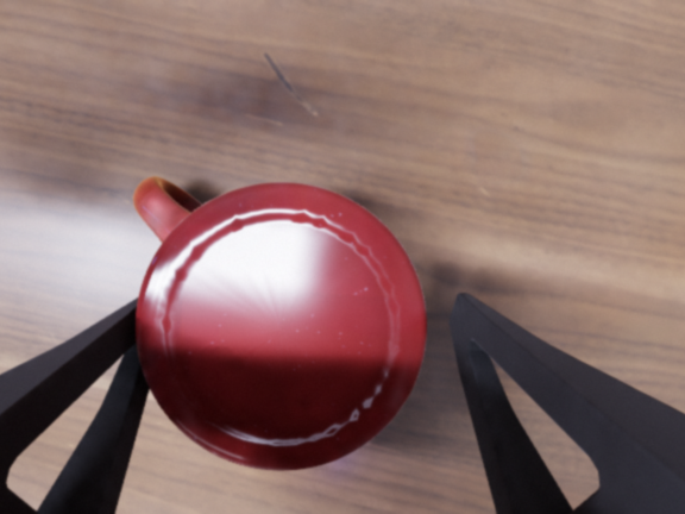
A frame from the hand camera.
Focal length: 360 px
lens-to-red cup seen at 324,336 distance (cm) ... 10
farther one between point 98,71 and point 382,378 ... point 98,71
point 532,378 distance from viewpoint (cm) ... 8
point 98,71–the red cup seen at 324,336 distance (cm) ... 17
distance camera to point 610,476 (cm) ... 6
